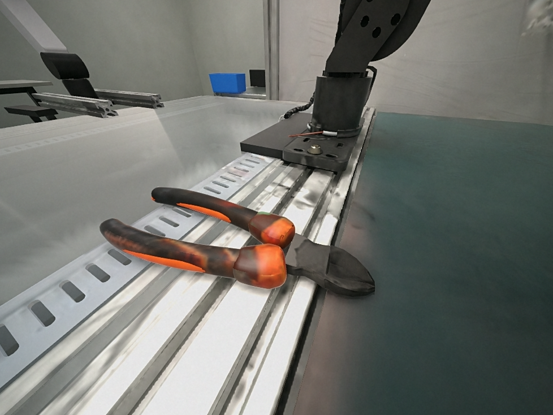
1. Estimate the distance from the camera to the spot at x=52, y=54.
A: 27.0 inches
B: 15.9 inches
B: 15.9 inches
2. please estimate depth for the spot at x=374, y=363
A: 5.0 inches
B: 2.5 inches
B: 2.5 inches
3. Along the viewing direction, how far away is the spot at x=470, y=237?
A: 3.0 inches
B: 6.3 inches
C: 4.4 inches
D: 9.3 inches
C: 4.4 inches
